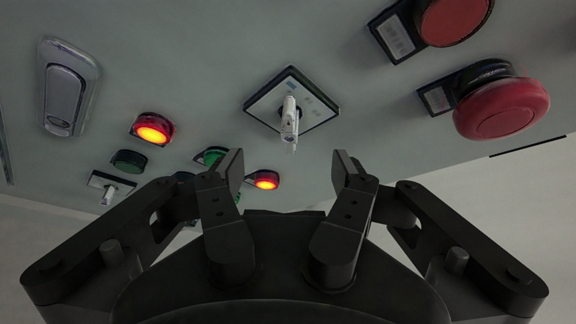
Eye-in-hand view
Input: What's the camera's distance to the point at <401, 234>?
Output: 10.6cm
Input: closer to camera: the point at <153, 174> or the point at <477, 230>?
Output: The point at <477, 230>
Input: Need depth of the point at <368, 31> from the camera.
Output: 12.7cm
Input: Is the point at <332, 50> located more distant from the camera compared to the point at <138, 216>?
Output: Yes
Input: distance camera the point at <546, 84>
Output: 14.8cm
Input: Q: distance between the point at <368, 31> and the point at <153, 174>?
Output: 28.7cm
